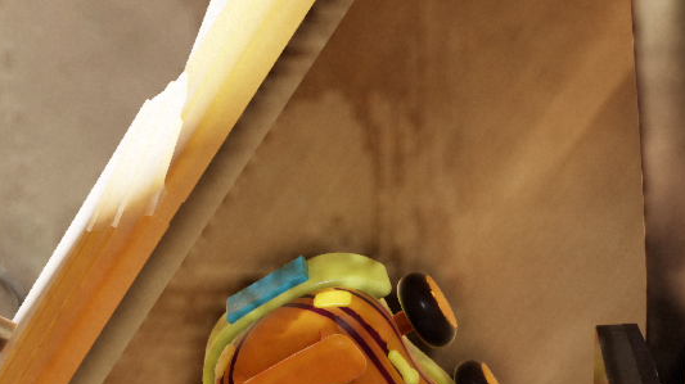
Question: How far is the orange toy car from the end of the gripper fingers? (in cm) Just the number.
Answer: 17.0

